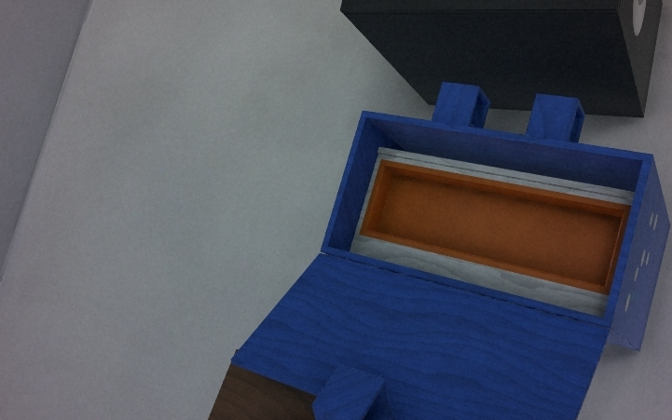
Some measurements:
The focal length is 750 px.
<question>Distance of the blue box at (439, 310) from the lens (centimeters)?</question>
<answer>Somewhere near 23.5 cm.</answer>
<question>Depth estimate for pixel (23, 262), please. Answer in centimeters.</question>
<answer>Pixel (23, 262) sits about 47.3 cm away.</answer>
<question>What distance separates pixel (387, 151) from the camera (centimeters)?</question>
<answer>I'd estimate 28.3 cm.</answer>
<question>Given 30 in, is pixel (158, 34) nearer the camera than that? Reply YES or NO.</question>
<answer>YES.</answer>
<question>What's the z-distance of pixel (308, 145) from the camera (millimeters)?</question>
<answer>About 399 mm from the camera.</answer>
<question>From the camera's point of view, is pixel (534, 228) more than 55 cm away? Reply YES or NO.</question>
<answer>NO.</answer>
